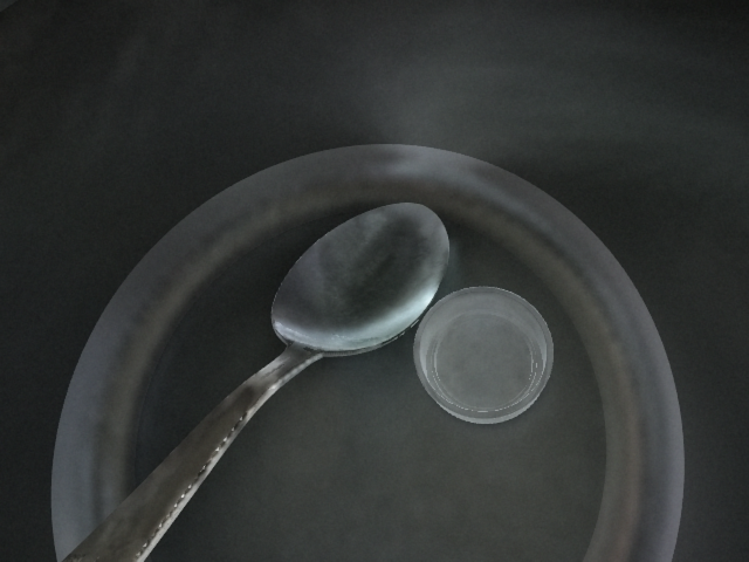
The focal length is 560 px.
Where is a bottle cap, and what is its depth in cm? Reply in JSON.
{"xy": [468, 350], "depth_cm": 12.9}
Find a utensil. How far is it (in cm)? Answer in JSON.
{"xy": [364, 260], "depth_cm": 14.0}
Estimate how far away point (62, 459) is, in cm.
12.8
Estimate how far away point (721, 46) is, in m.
0.070
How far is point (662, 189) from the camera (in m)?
0.092
